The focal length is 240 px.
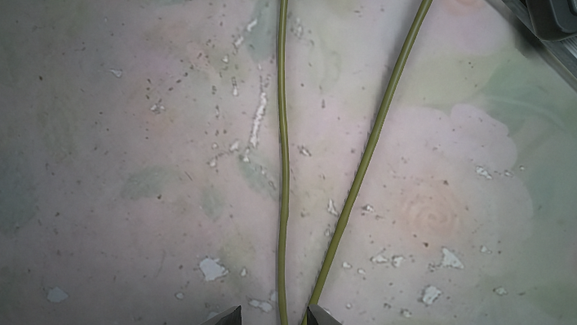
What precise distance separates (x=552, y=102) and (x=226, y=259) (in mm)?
216

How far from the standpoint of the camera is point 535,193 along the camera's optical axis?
5.68 inches

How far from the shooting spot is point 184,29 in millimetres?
147

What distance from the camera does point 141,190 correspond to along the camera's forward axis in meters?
0.146

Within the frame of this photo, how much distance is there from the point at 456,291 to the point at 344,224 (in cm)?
8.0

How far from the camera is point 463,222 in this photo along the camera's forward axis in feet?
0.473

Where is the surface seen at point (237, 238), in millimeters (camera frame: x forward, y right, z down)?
(146, -31, 46)

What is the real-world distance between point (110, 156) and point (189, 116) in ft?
0.174

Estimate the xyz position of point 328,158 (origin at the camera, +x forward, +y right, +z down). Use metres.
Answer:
(0.145, 0.024, -0.002)

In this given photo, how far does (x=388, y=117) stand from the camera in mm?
145

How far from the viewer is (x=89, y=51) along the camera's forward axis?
0.147 meters

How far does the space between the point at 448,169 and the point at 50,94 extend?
24.1cm

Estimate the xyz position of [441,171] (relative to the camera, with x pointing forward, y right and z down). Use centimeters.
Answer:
(14.5, 9.1, 0.6)

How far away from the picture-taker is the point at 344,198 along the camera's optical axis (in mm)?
145

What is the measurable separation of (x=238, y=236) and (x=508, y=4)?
0.216 m

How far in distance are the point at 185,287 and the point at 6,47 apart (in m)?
0.177

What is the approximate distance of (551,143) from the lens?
0.475 ft

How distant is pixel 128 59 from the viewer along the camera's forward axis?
0.147m
